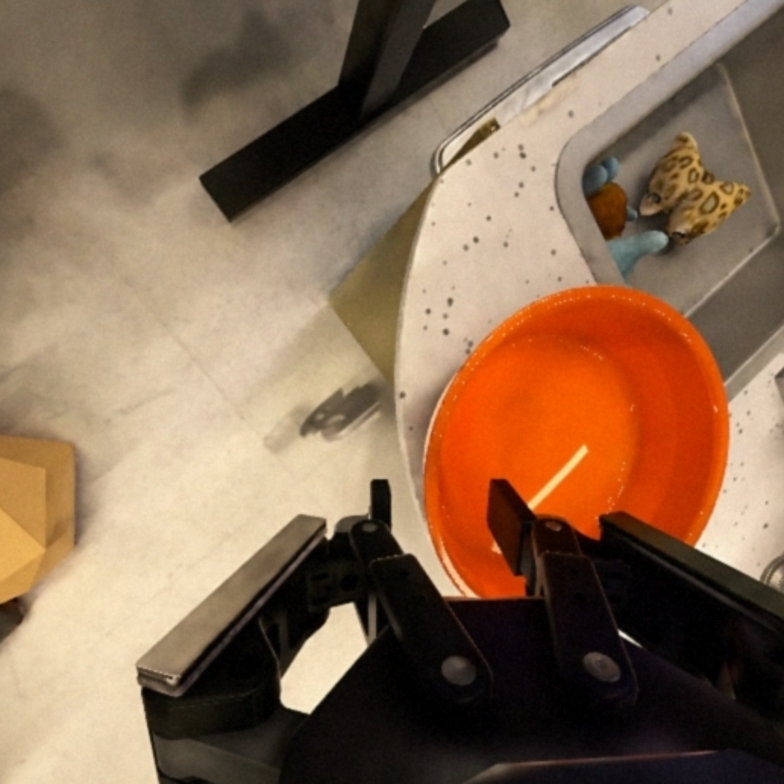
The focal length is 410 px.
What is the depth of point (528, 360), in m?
0.21
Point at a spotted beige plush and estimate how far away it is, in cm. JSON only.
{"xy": [701, 211], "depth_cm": 27.5}
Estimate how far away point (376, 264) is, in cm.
43.0
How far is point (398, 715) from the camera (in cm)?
6.9
